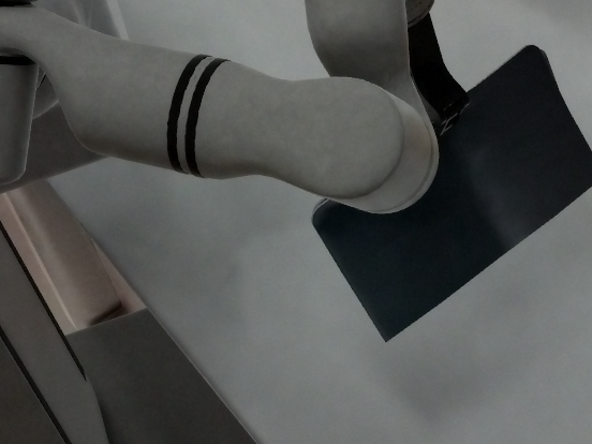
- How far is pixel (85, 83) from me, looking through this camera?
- Around 1.26m
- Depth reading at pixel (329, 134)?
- Around 1.18m
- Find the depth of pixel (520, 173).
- Around 1.59m
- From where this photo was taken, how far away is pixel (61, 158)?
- Around 1.61m
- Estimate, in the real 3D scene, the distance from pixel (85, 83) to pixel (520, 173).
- Around 0.44m
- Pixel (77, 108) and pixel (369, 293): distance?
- Around 0.37m
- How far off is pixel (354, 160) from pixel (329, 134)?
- Around 0.02m
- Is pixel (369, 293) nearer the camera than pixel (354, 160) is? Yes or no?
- No
